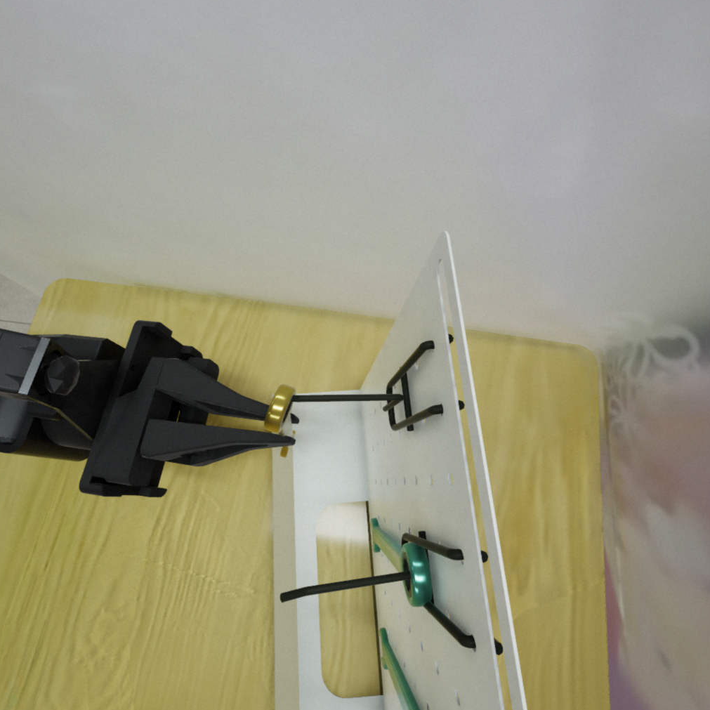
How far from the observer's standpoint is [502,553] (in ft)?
1.175

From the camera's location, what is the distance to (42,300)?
425 mm

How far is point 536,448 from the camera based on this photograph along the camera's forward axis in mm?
386

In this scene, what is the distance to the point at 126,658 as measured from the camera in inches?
13.02

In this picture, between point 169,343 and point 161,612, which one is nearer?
point 169,343

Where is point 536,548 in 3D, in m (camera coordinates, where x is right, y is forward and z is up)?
(0.161, 0.360, -0.172)

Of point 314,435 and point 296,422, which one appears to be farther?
point 314,435

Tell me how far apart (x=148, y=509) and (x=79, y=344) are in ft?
0.624

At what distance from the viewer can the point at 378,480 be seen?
305 mm

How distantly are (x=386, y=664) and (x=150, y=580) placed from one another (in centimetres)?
21.2

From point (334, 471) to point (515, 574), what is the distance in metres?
0.181

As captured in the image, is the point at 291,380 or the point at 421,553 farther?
the point at 291,380

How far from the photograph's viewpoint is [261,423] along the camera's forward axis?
0.389m

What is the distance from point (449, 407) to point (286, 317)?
302 mm

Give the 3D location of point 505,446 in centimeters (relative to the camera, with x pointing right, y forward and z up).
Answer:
(14.4, 38.6, -8.8)

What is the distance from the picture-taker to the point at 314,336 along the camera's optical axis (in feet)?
1.368

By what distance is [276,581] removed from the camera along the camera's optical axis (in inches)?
13.46

